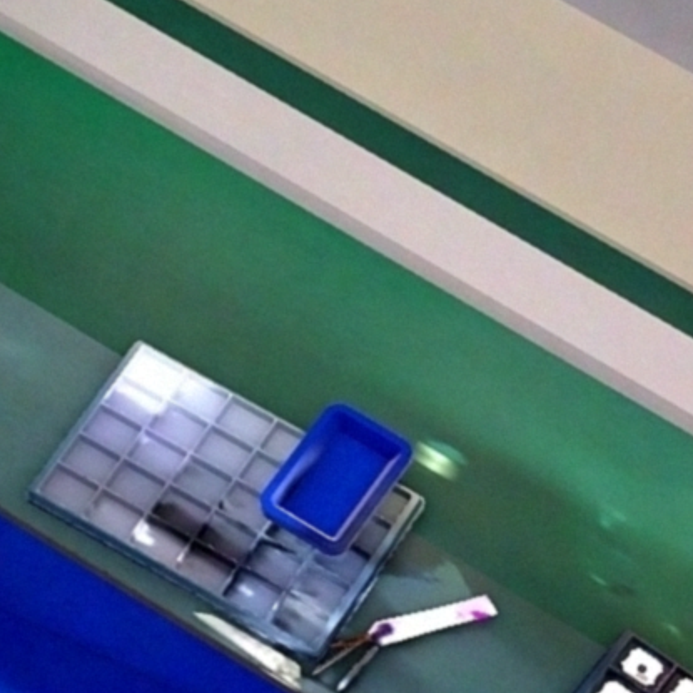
Q: Taking 22 feet as the threshold, is the spot at pixel <478, 366> beyond it from the camera? Return a boolean.
A: False
Q: What is the depth value of the small blue bin located at <311, 508>?
A: 14.5 feet.
Q: how far away is the spot at pixel <189, 24> from the camera in this shot
A: 15.8 feet.
Q: From where this photo was taken, how far away is the spot at pixel <575, 668>?
A: 14.2 feet.
Q: Estimate how far the spot at pixel <418, 161> lies from the spot at pixel <478, 366> in the physical scene.
A: 1.1 feet.
Q: What's the camera's distance to the spot at pixel <321, 351>?
A: 15.0 feet.
